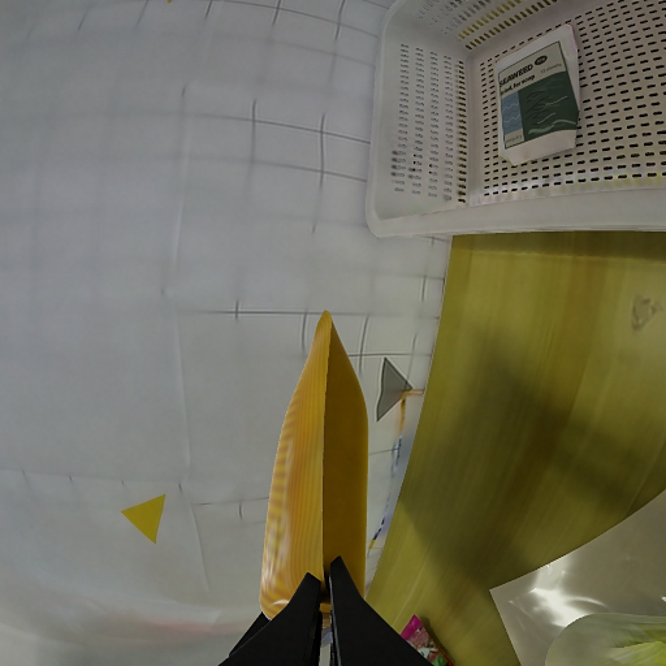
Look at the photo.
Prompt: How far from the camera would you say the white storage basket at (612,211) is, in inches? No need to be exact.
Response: 4 inches.

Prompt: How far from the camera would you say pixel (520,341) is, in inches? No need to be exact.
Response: 10 inches.

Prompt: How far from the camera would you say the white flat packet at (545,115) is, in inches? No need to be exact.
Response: 7 inches.

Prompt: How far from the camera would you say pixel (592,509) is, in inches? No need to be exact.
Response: 7 inches.

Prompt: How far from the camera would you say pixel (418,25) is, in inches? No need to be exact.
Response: 9 inches.

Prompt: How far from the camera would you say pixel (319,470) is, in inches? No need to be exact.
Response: 5 inches.

